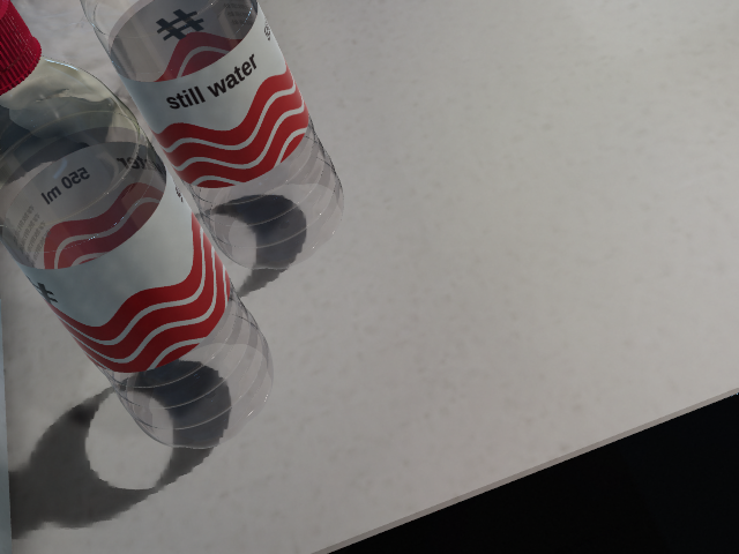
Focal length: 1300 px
**Question:** i need the depth for point <714, 72>
(in centimetres)
**Answer:** 59.4 centimeters

**Question:** How distant is point <237, 286> from point <379, 443> in centimetres?
**Answer:** 12.2 centimeters

**Question:** For this image, is the camera closer to the clear water bottle at pixel <82, 155> or not, when compared with point <599, 159>? Return a boolean.
**Answer:** True

**Question:** Between the clear water bottle at pixel <82, 155> and point <586, 291>, what's the distance in centimetres?
**Answer:** 21.5 centimeters

**Question:** Estimate the distance from the camera to point <276, 320>. (in centimetres)
**Answer:** 56.9 centimeters

**Question:** Is point <237, 286> more distant from the camera than 100 centimeters? Return a boolean.
**Answer:** False

**Question:** Would you say point <385, 313> sits under 30 centimeters away from the camera? Return a boolean.
**Answer:** False

**Question:** Find the depth of point <379, 443>. (in centimetres)
**Answer:** 50.7 centimeters

